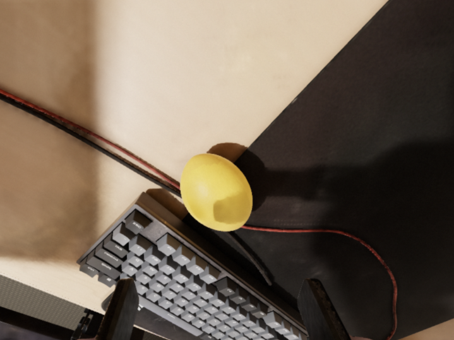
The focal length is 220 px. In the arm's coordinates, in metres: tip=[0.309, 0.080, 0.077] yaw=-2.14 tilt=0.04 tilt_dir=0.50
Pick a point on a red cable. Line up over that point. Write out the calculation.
Red cable: pixel (10, 95)
Where the gripper would land: (216, 214)
Gap right in the image ≈ -0.170 m
Gap up in the image ≈ 0.081 m
Image right, in the arm's axes = (cos(yaw), sin(yaw)) = (cos(-2.14), sin(-2.14)) = (-0.539, -0.842)
Image up, in the arm's axes = (-sin(yaw), cos(yaw)) = (0.842, -0.539)
Move = gap right * image right + gap up * image up = -0.170 * (-0.539, -0.842) + 0.081 * (0.842, -0.539) = (0.160, 0.099) m
Target = tip + move = (0.309, 0.080) + (0.160, 0.099) = (0.469, 0.179) m
Distance to move = sqrt(0.160^2 + 0.099^2) = 0.188 m
Lined up before the move (within 0.02 m)? 0.188 >= 0.02, so no
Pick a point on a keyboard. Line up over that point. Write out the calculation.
Keyboard: pixel (197, 293)
Where the gripper would land: (216, 214)
Gap right in the image ≈ -0.017 m
Gap up in the image ≈ -0.121 m
Image right, in the arm's axes = (cos(yaw), sin(yaw)) = (cos(-2.14), sin(-2.14)) = (-0.539, -0.842)
Image up, in the arm's axes = (-sin(yaw), cos(yaw)) = (0.842, -0.539)
Move = gap right * image right + gap up * image up = -0.017 * (-0.539, -0.842) + (-0.121) * (0.842, -0.539) = (-0.093, 0.080) m
Target = tip + move = (0.309, 0.080) + (-0.093, 0.080) = (0.216, 0.160) m
Distance to move = sqrt((-0.093)^2 + 0.080^2) = 0.123 m
Lined up before the move (within 0.02 m)? 0.123 >= 0.02, so no
